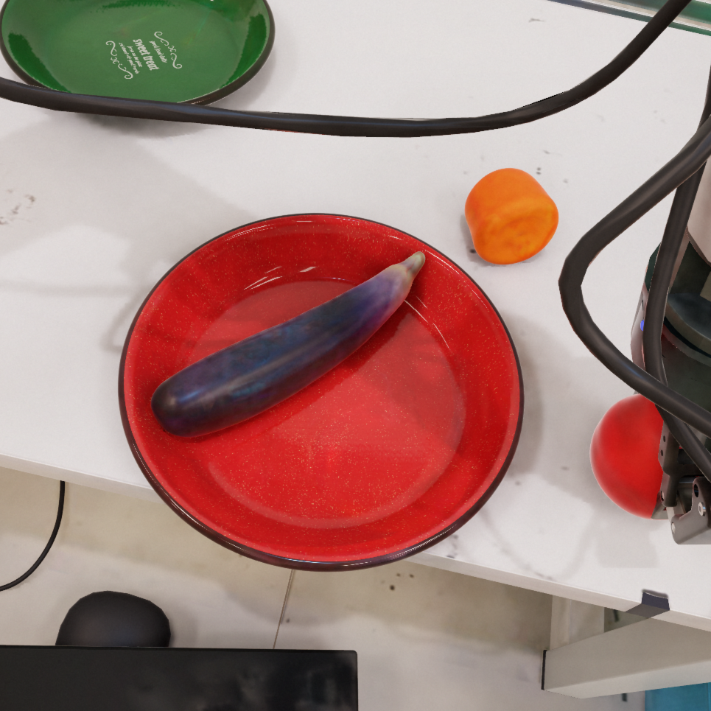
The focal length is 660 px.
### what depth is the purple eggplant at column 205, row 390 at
The distance between the lens and the purple eggplant at column 205, row 390 is 37.6 centimetres.

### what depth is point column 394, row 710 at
Along the camera's viewing axis, point column 394, row 710 is 82.3 centimetres out.

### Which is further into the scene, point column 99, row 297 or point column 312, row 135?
Checking point column 99, row 297 against point column 312, row 135, the farther from the camera turns out to be point column 312, row 135.

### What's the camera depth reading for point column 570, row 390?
The estimated depth of point column 570, row 390 from the camera is 45.7 centimetres.

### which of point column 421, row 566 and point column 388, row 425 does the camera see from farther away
Out of point column 421, row 566 and point column 388, row 425, the one further from the camera is point column 421, row 566.

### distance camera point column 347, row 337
The camera sees point column 347, row 337 at a depth of 41.9 centimetres.

